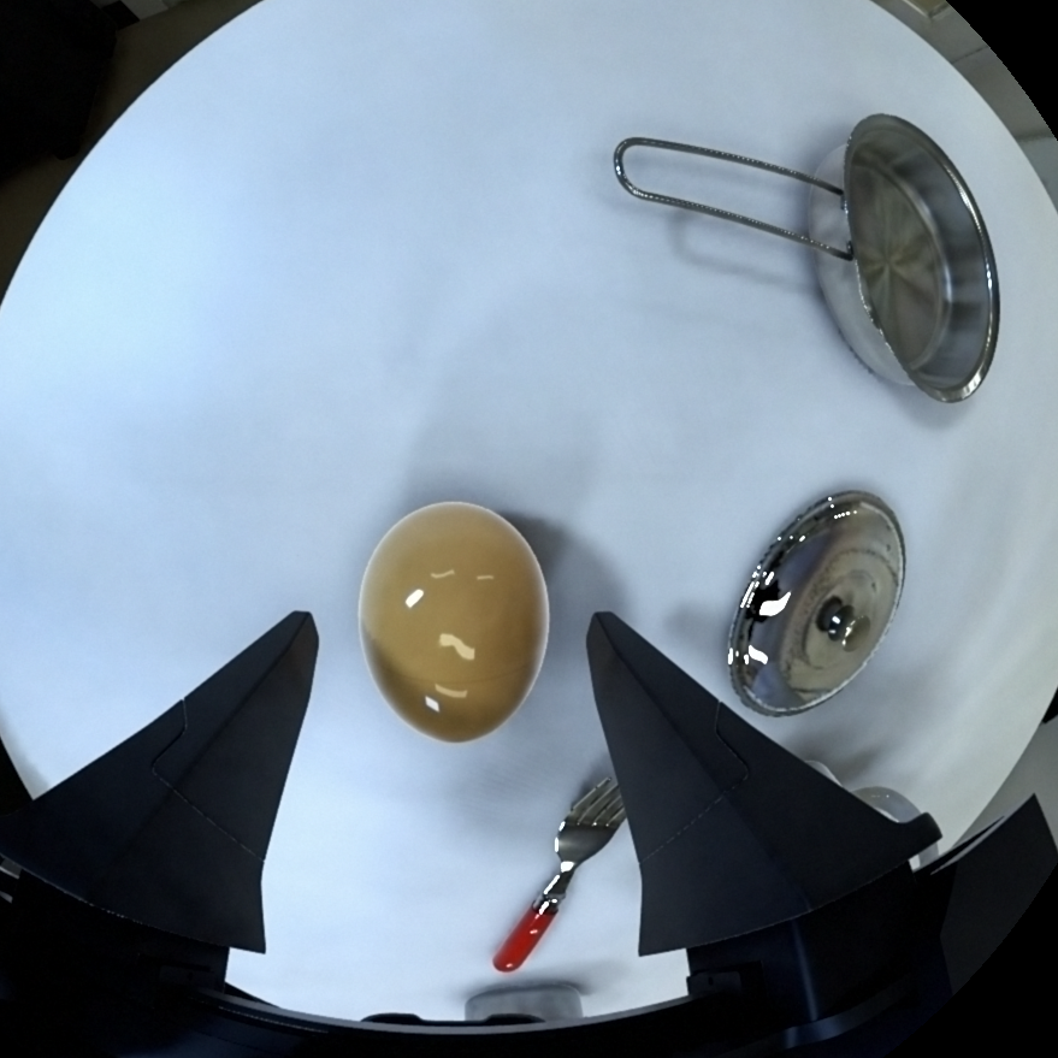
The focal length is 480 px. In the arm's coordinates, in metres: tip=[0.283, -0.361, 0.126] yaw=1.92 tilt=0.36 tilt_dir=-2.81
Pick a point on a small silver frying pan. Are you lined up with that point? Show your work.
Small silver frying pan: pixel (932, 271)
Going straight down, the gripper lands at: (452, 562)
Offset right in the picture: about 0.191 m
Offset up in the picture: about 0.111 m
Picture right, in the arm's axes = (cos(yaw), sin(yaw)) = (cos(1.92), sin(1.92)) = (-0.342, 0.940)
Picture up, in the arm's axes = (-sin(yaw), cos(yaw)) = (-0.940, -0.342)
Move = offset right * picture right + offset up * picture up = 0.191 * (-0.342, 0.940) + 0.111 * (-0.940, -0.342) = (-0.170, 0.142) m
New position = tip + move = (0.283, -0.361) + (-0.170, 0.142) = (0.113, -0.219) m
Length of the move = sqrt((-0.170)^2 + 0.142^2) = 0.222 m
Lined up (within 0.02 m)? 0.222 >= 0.02, so no
